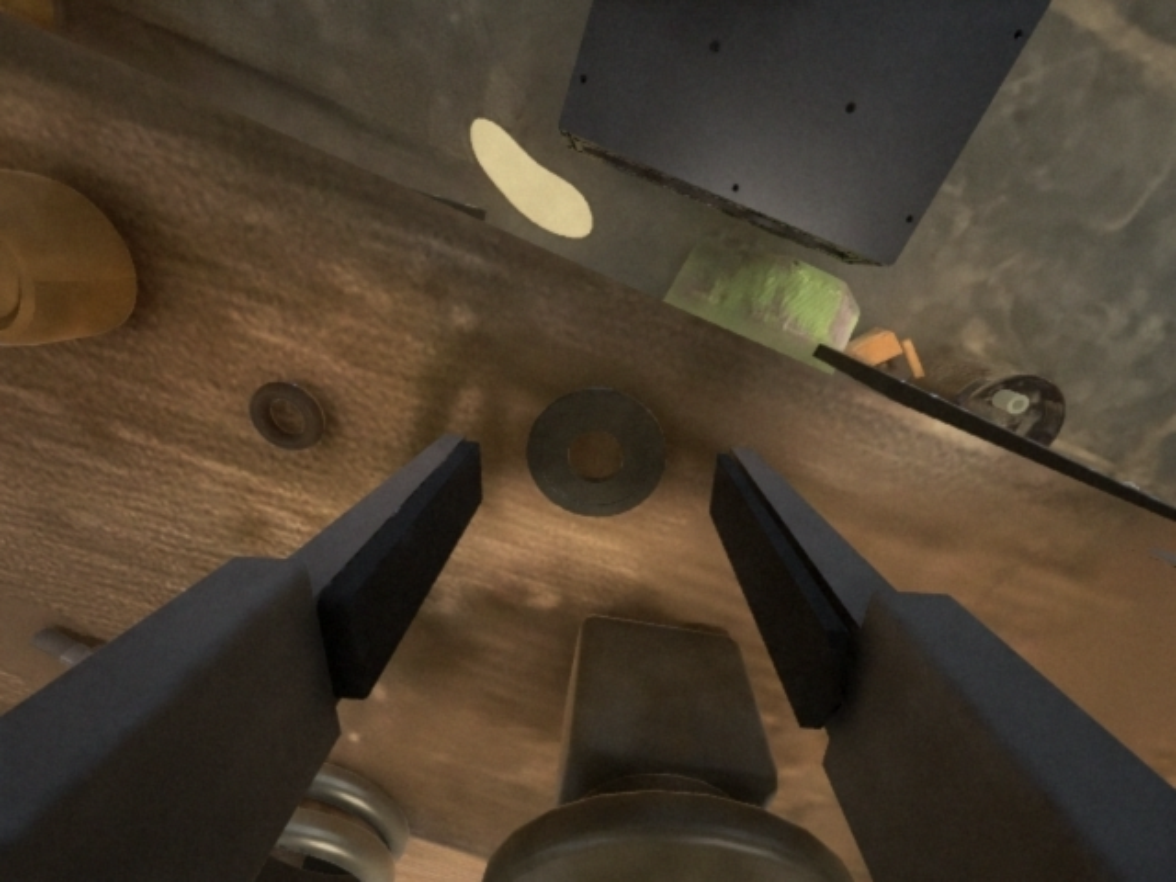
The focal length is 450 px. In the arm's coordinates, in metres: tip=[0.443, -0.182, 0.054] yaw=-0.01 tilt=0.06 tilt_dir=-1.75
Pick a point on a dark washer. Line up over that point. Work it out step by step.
Dark washer: at (596, 493)
Spot straight below the gripper: (597, 457)
Offset right in the image ≈ 0.001 m
Offset up in the image ≈ -0.007 m
Image right, in the arm's axes = (cos(yaw), sin(yaw)) = (cos(-0.01), sin(-0.01)) = (1.000, -0.010)
Image up, in the arm's axes = (-sin(yaw), cos(yaw)) = (0.010, 1.000)
Move = offset right × image right + offset up × image up = 0.001 × (1.000, -0.010) + (-0.007) × (0.010, 1.000) = (0.001, -0.007) m
Goal = tip + move = (0.443, -0.182) + (0.001, -0.007) = (0.444, -0.189) m
Length of the move = √(0.001² + (-0.007)²) = 0.007 m
Lined up before moving (within 0.02 m)? 0.007 < 0.02, so yes
